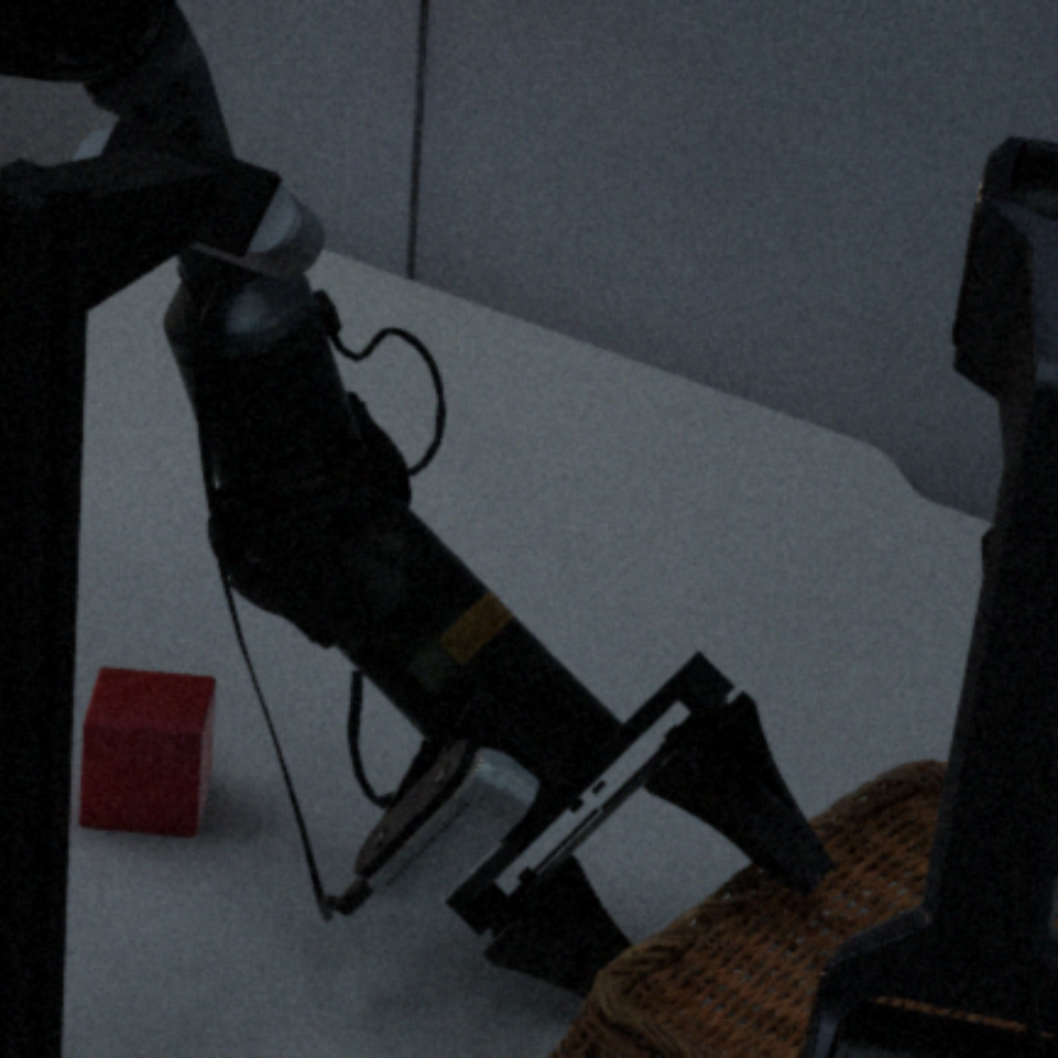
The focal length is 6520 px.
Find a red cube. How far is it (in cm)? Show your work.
Position in the image: (126, 789)
Edge pixels: (140, 832), (154, 671)
Size in pixels = √((154 - 140)² + (832 - 671)²) = 162 px
Physical size ≈ 6.7 cm
Depth = focal length × physical size / size in pixels = 6520 × 6.7 / 162 = 269.7 cm
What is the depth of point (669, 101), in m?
2.98
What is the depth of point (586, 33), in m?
3.00
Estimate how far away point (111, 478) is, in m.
2.92
